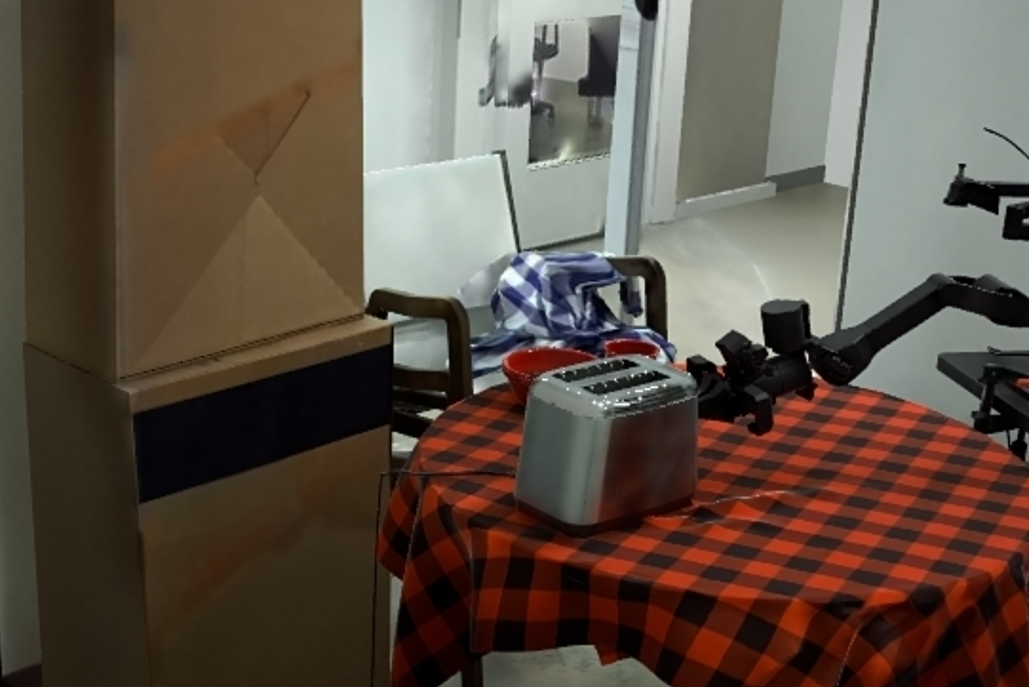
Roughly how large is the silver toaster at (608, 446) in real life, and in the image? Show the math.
Actual size ≈ 24.2 cm
Edge pixels: (521, 446), (698, 446)
Size in the image = 698 - 521 = 177 px
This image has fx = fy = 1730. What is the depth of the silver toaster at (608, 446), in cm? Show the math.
Distance = focal length × actual size / size in the image = 1730 × 24.2 / 177 = 236.5 cm
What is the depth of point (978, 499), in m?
2.462
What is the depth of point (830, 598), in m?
2.134
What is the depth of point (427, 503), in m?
2.396
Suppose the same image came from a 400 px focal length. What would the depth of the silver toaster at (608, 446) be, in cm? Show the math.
Distance = focal length × actual size / size in the image = 400 × 24.2 / 177 = 54.7 cm
